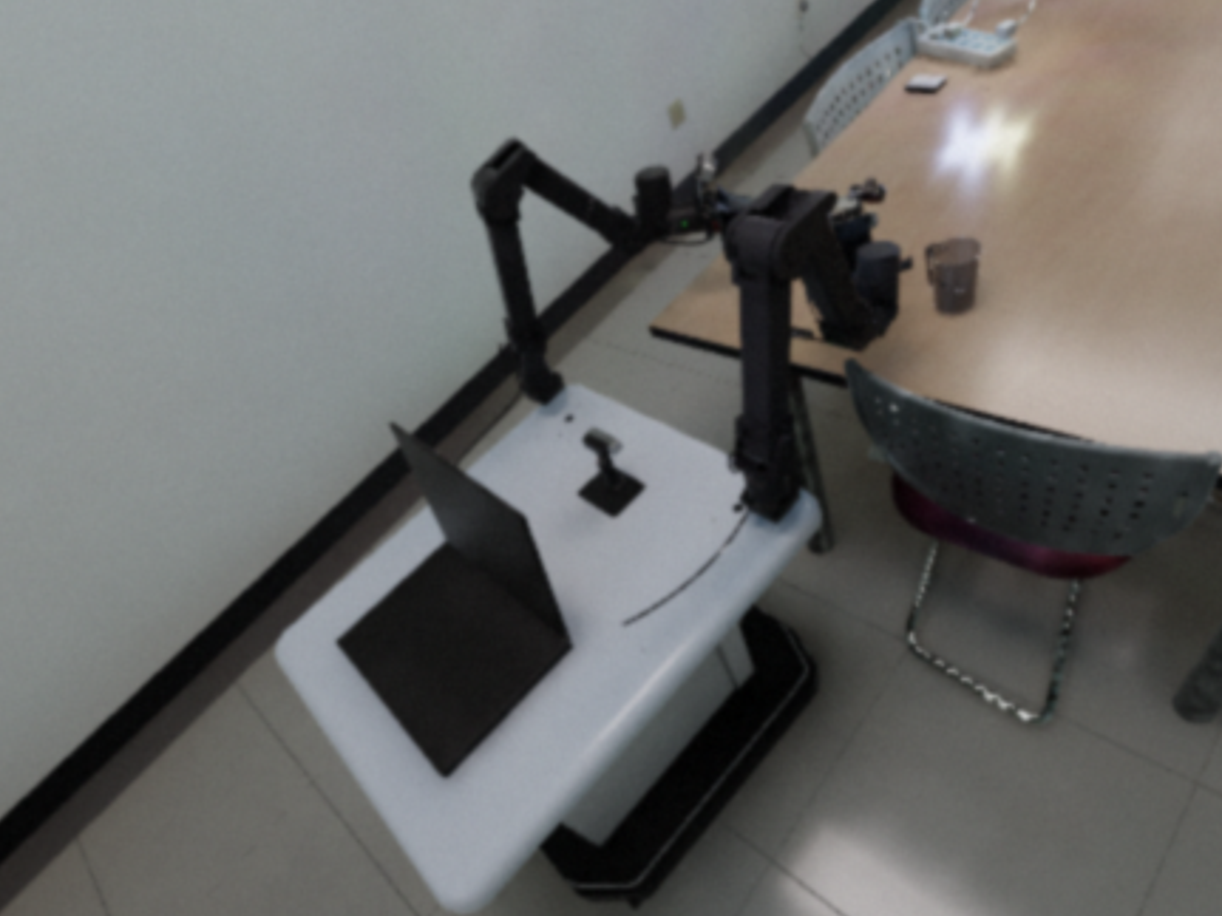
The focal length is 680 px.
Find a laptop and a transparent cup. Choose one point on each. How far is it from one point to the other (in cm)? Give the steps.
Laptop: at (483, 636), depth ~ 107.7 cm
Transparent cup: at (954, 279), depth ~ 109.9 cm
Offset across the image ~ 95.5 cm
Depth offset = 109.9 - 107.7 = 2.2 cm
Distance = sqrt(offset across the image**2 + depth offset**2) = sqrt(95.5**2 + 2.2**2) = 95.5 cm
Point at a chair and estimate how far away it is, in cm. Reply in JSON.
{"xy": [1005, 483], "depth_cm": 101.6}
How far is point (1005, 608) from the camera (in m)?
1.621
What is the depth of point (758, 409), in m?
0.909
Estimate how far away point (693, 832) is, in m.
1.480
